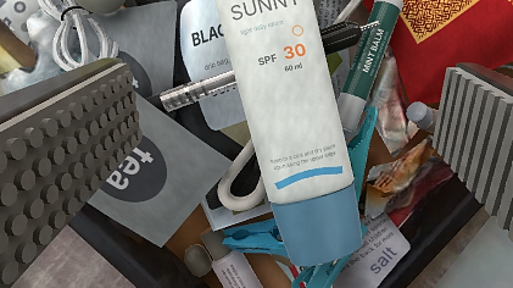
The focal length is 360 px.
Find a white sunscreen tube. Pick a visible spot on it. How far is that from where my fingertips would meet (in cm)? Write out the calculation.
Where the fingertips would meet: pixel (288, 92), depth ≈ 10.5 cm
White sunscreen tube: pixel (297, 167), depth ≈ 15.6 cm
Forward = object depth − fingertip depth = 15.6 − 10.5 = 5.1 cm
Right of the fingertips ≈ 0.4 cm
Down from the fingertips ≈ 2.7 cm
Total distance = √(forward² + right² + down²) = √(5.1² + 0.4² + 2.7²) = 5.8 cm
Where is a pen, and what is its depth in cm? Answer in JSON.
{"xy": [190, 90], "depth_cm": 17.2}
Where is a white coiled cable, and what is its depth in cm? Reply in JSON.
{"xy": [110, 49], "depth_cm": 18.3}
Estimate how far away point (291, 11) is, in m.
0.160
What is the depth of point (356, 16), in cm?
22.5
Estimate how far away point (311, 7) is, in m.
0.163
